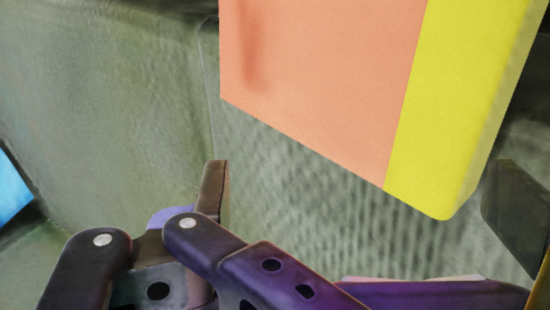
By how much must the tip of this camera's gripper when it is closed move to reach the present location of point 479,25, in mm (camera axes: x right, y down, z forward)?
(47, -51, 3)

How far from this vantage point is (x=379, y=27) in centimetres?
20.5

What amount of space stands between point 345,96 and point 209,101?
11.74 inches

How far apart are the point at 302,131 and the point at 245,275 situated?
17.9 cm

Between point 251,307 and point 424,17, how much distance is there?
0.140 metres

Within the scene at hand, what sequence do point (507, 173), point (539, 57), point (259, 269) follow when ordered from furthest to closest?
point (539, 57) → point (507, 173) → point (259, 269)

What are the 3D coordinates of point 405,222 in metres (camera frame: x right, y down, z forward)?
(0.091, 0.047, 0.337)

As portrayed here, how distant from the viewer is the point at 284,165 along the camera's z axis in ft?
1.427

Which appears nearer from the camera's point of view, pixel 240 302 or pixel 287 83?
pixel 240 302

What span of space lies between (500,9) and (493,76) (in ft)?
0.083

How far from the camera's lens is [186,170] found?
61.9 cm

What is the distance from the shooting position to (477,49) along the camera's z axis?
0.593 ft

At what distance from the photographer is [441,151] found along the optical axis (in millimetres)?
210

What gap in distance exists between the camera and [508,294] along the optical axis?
0.309 ft

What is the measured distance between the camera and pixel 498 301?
93 mm

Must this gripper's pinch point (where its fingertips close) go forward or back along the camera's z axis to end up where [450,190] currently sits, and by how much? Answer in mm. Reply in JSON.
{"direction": "forward", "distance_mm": 44}

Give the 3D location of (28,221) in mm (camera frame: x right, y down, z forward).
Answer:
(-543, 147, 1070)

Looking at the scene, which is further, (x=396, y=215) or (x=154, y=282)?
(x=396, y=215)

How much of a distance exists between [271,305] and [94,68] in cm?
64.8

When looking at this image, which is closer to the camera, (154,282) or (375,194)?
(154,282)

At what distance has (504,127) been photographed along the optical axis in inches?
11.01

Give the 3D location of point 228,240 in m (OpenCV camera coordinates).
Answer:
(-0.010, 0.019, 0.107)

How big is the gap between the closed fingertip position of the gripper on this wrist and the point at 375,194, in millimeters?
187

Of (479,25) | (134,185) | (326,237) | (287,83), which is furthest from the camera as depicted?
(134,185)

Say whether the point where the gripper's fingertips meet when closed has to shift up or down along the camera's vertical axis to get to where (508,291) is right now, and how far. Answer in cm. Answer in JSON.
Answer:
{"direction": "down", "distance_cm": 2.3}

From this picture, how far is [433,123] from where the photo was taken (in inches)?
8.14
